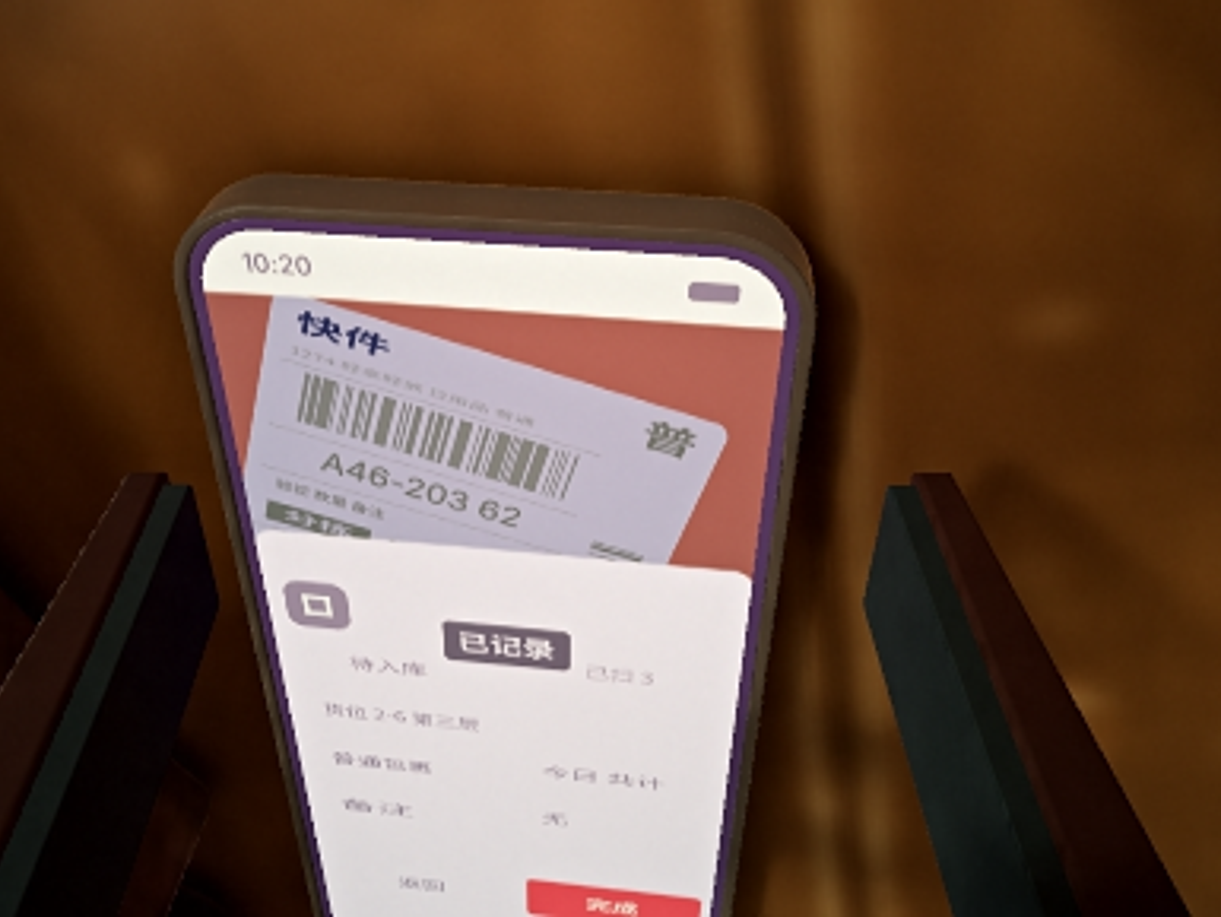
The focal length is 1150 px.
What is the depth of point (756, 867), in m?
0.212
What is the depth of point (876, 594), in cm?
13.2
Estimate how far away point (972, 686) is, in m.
0.104
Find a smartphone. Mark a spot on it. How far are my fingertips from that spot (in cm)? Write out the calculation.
Where the fingertips would meet: pixel (542, 472), depth ≈ 14.4 cm
Smartphone: pixel (369, 350), depth ≈ 14.4 cm
Ahead = object depth - fingertip depth = 14.4 - 14.4 = 0.0 cm
Right of the fingertips ≈ -2.2 cm
Down from the fingertips ≈ -1.5 cm
Distance = √(ahead² + right² + down²) = √(0.0² + (-2.2)² + (-1.5)²) = 2.7 cm
